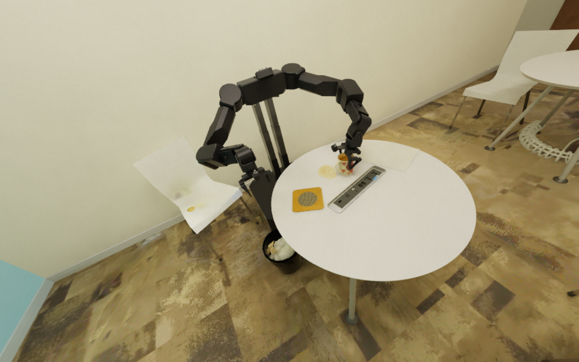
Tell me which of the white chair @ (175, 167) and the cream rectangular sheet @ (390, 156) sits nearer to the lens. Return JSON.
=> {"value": "cream rectangular sheet"}
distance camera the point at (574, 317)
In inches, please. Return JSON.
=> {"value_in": 39.5}
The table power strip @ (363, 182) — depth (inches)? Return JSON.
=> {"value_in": 39.0}
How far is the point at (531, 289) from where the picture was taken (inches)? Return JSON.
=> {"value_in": 44.0}
